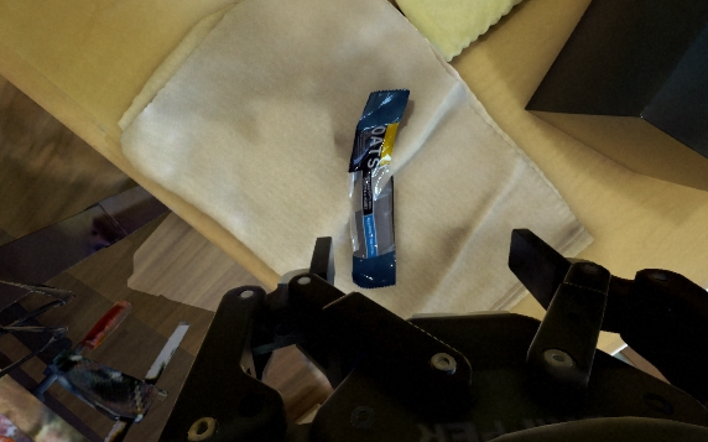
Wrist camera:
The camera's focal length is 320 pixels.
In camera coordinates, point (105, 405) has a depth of 36 cm.
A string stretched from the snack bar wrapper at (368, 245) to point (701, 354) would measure 19 cm.
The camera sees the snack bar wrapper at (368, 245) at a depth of 26 cm.
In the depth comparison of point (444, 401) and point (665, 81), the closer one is point (444, 401).
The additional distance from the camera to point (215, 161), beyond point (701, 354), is 17 cm.
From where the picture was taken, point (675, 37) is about 15 cm away.
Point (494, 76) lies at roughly 25 cm from the camera.
